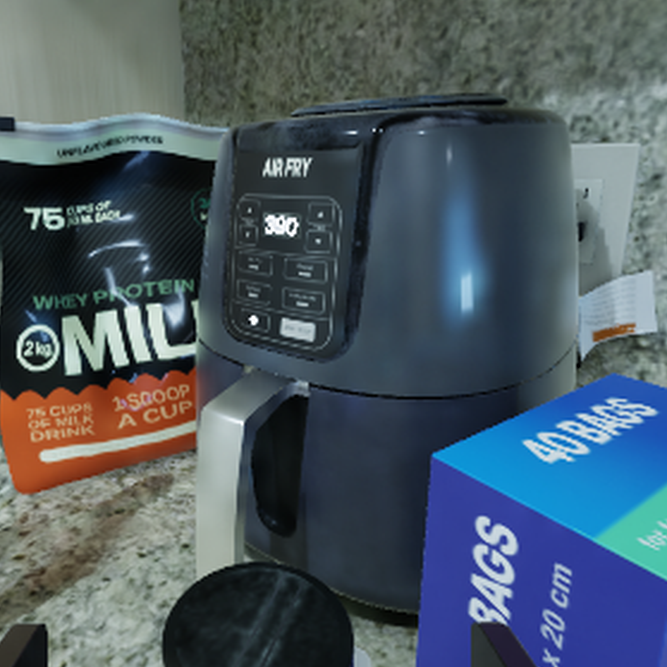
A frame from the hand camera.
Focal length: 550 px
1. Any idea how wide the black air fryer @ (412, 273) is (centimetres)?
23.5
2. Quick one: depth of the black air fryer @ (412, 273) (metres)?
0.289
